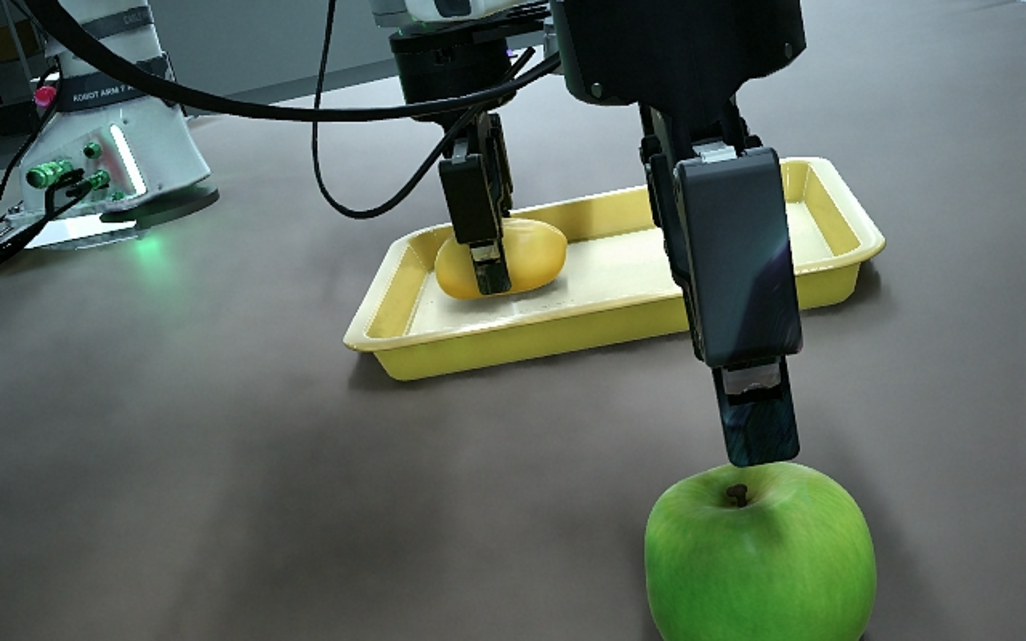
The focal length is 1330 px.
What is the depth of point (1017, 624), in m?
0.472
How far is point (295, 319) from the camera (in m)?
0.999
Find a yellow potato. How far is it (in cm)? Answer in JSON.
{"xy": [537, 241], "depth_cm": 89.7}
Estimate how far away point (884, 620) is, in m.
0.490
